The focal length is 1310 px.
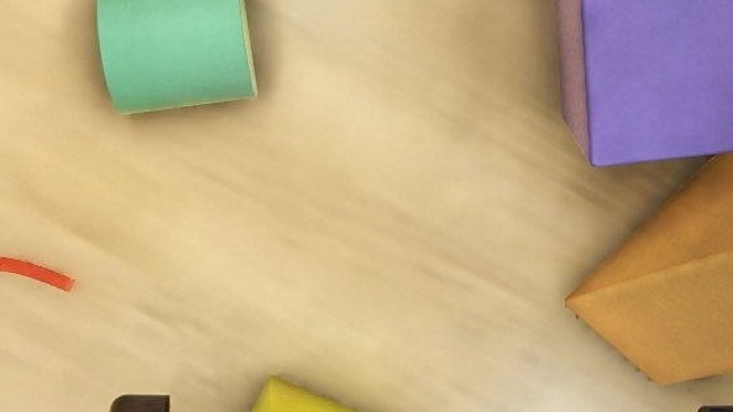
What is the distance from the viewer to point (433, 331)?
1.215 ft

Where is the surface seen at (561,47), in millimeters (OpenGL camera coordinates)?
(49, 40, -336)

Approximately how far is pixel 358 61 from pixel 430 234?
52 mm

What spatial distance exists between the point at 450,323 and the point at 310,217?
4.9 cm

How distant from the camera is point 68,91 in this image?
34.1 cm

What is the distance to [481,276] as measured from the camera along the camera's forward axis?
36.5 centimetres

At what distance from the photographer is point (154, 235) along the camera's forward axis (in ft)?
1.170

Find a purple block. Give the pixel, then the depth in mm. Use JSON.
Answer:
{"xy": [643, 103], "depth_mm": 311}

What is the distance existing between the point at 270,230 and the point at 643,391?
0.113m

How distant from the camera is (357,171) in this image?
0.353 meters

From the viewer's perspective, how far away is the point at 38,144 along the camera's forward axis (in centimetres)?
34.6

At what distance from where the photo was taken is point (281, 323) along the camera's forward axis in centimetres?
36.7

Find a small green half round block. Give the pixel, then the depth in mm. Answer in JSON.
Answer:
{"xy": [184, 61], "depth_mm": 321}

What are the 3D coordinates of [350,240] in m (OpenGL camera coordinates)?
(-0.004, -0.009, -0.360)

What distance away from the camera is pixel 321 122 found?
348mm
